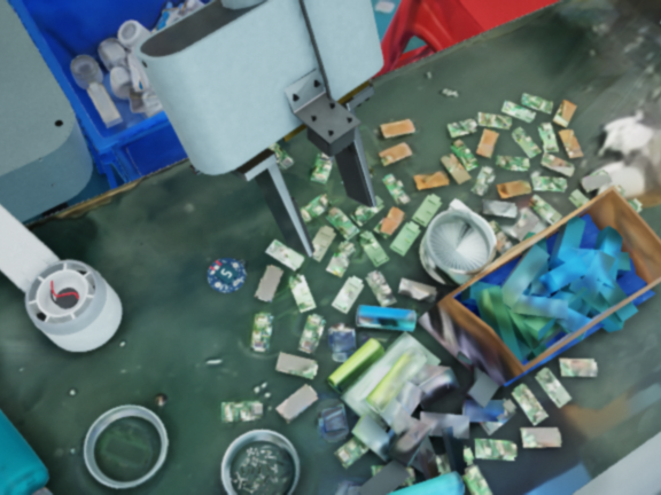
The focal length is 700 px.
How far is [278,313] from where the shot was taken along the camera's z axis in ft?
1.923

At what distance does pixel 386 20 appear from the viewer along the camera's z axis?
67.84 inches

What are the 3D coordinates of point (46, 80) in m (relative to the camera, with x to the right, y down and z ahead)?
(-0.458, -0.269, 1.142)

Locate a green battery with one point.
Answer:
[354,371]

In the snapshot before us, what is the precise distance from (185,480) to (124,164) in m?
0.804

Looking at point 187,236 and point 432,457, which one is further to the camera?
point 187,236

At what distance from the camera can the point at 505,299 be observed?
566 mm

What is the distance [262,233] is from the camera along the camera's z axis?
617 millimetres

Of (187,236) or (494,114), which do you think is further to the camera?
(494,114)

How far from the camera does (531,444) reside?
554mm

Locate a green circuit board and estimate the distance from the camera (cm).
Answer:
(426, 212), 63.9 cm

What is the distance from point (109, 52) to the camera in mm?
1517

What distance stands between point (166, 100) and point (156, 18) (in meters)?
1.298

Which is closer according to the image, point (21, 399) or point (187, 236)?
point (21, 399)

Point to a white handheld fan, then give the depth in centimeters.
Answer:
(54, 307), 52.6 centimeters

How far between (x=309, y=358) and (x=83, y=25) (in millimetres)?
1204

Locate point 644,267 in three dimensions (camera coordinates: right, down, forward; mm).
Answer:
(275, 18, 612)

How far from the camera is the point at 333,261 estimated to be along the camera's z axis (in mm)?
609

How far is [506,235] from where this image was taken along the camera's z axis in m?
0.639

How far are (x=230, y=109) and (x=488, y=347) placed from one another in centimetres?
26.9
